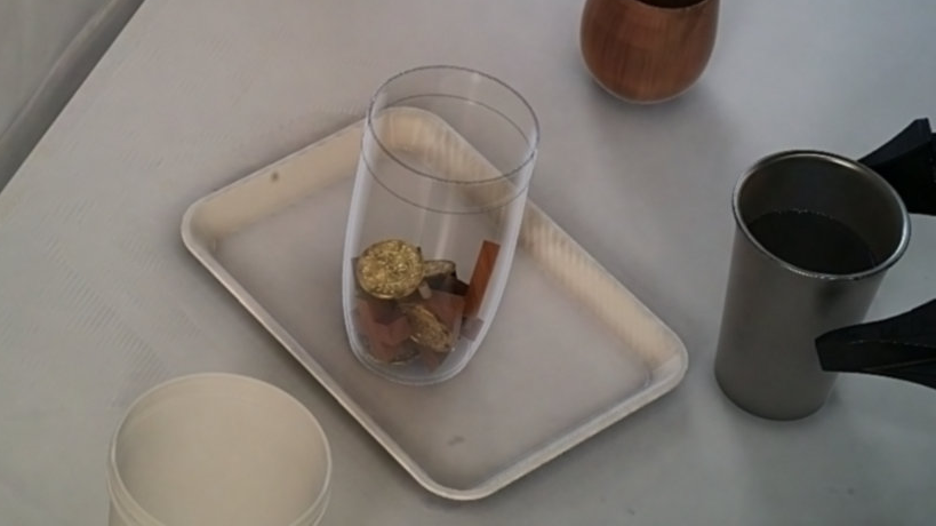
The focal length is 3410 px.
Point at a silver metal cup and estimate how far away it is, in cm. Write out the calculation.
Position in the image: (792, 232)
Edge pixels: (799, 419), (828, 152)
Apparent size = sqrt((828 - 799)^2 + (419 - 152)^2) = 269 px
True size: about 14.1 cm
Distance from the camera = focal length * true size / apparent size = 3410 * 14.1 / 269 = 178.7 cm
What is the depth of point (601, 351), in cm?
177.8
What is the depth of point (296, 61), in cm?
191.6
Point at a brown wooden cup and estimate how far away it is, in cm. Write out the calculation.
Position in the image: (633, 24)
Edge pixels: (585, 1), (716, 34)
Apparent size = sqrt((716 - 585)^2 + (34 - 1)^2) = 135 px
True size: about 7.5 cm
Distance from the camera = focal length * true size / apparent size = 3410 * 7.5 / 135 = 189.4 cm
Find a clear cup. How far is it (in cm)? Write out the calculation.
Position in the image: (452, 217)
Edge pixels: (402, 383), (465, 68)
Apparent size = sqrt((465 - 402)^2 + (383 - 68)^2) = 321 px
True size: about 16.6 cm
Distance from the camera = focal length * true size / apparent size = 3410 * 16.6 / 321 = 176.3 cm
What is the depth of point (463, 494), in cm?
167.5
